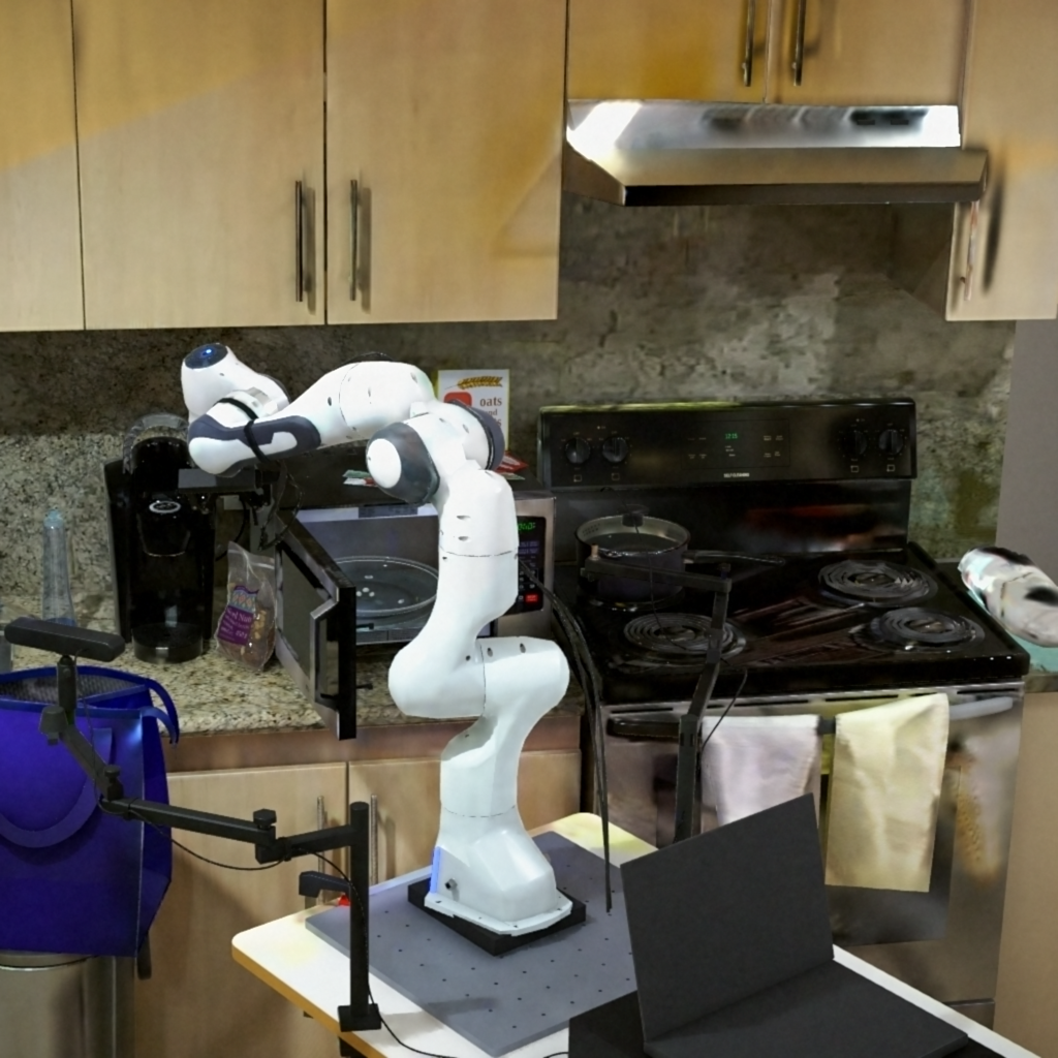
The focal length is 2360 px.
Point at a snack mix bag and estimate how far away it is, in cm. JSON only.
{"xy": [251, 617], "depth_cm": 401.9}
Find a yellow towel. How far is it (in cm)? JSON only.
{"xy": [879, 755], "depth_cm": 393.4}
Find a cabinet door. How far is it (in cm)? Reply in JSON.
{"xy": [452, 122], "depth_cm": 389.6}
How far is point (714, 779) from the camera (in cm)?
390.8
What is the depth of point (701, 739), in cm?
392.5
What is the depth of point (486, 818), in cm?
336.3
